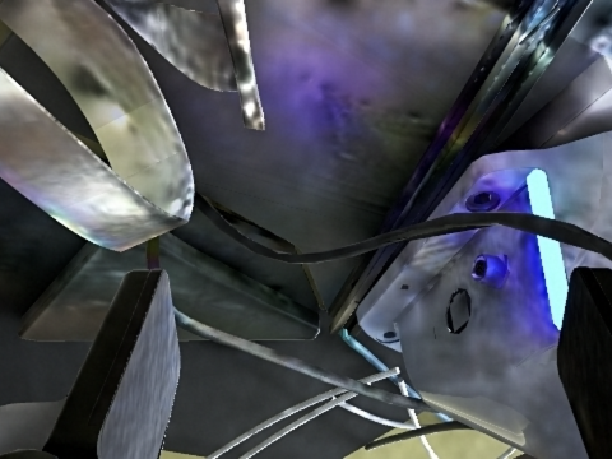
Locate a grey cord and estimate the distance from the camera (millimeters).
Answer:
[446,426], 493 millimeters

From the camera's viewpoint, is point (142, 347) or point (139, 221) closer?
point (142, 347)

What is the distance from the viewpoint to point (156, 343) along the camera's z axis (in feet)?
0.341

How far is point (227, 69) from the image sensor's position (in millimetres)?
253

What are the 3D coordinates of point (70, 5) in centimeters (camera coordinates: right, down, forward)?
(-8.9, -8.4, 26.7)

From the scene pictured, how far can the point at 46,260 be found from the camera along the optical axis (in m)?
0.455

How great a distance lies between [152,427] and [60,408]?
0.017m

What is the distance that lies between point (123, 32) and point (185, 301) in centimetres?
22.6

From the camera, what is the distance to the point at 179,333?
1.639ft

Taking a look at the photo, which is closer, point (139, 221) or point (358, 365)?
point (139, 221)

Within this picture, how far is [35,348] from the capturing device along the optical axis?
545mm

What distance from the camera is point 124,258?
426 mm

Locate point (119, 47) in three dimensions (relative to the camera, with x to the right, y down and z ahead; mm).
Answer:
(-75, -73, 284)

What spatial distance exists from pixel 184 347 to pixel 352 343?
0.134 meters

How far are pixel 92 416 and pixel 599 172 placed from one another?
26.9 cm

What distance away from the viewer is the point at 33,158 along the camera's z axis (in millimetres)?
217

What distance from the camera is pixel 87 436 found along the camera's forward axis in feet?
0.261

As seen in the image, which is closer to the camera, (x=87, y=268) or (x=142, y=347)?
(x=142, y=347)
